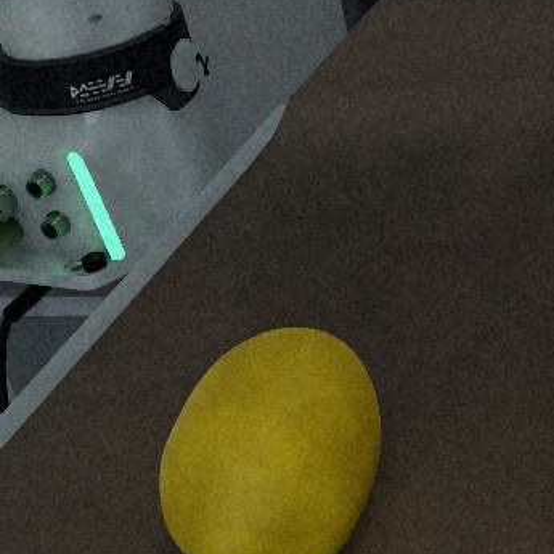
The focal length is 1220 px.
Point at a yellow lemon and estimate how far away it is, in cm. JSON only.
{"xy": [270, 435], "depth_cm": 33.8}
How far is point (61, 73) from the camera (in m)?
0.730
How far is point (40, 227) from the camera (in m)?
0.775
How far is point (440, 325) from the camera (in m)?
0.478
